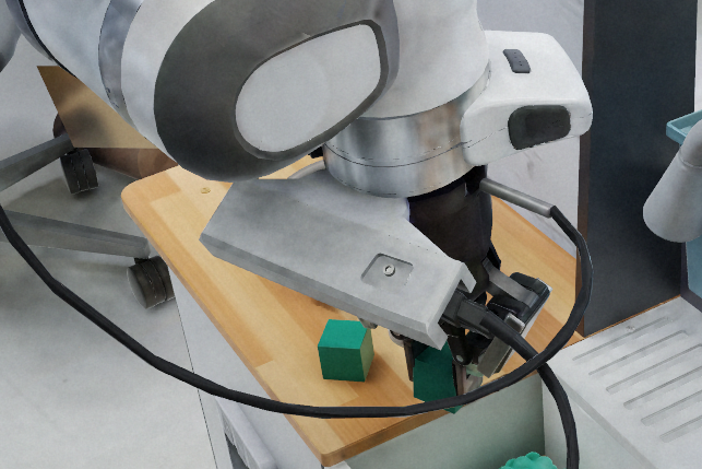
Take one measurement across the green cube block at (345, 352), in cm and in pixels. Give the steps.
Physical span ≈ 4.0 cm
Opposite edges: (343, 380), (348, 320)
Span in the image = √((348 − 343)² + (380 − 320)²) = 60 px
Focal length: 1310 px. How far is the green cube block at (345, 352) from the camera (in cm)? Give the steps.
Depth = focal length × physical span / span in the image = 1310 × 4.0 / 60 = 87.3 cm
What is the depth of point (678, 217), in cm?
74.3
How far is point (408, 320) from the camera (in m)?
0.569
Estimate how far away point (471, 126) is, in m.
0.600
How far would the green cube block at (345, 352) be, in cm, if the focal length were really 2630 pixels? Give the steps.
Depth = focal length × physical span / span in the image = 2630 × 4.0 / 60 = 175.3 cm
